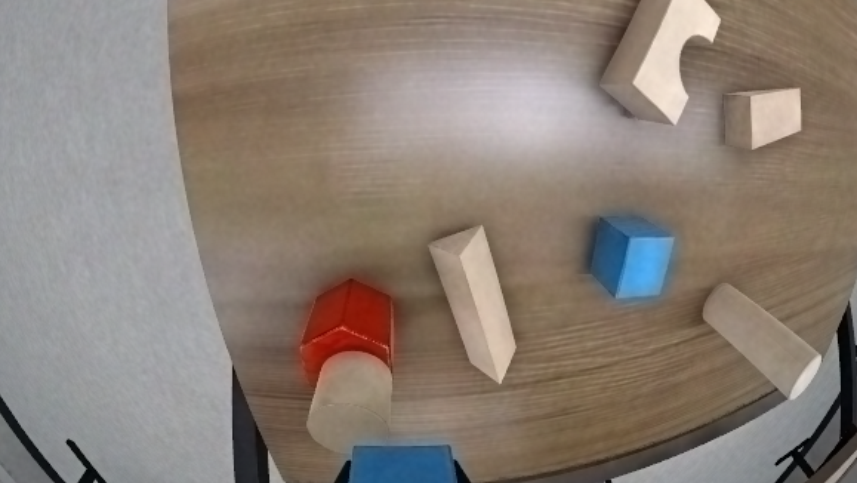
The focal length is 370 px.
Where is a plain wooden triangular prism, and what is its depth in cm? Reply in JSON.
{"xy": [469, 283], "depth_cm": 14.9}
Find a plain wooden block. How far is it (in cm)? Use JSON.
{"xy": [767, 120], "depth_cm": 12.6}
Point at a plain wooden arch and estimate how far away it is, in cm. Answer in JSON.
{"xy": [653, 67], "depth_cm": 11.4}
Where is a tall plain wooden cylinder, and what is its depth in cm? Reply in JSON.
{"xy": [776, 347], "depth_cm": 11.2}
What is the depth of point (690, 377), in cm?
19.8
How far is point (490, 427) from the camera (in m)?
0.207
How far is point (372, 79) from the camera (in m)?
0.147
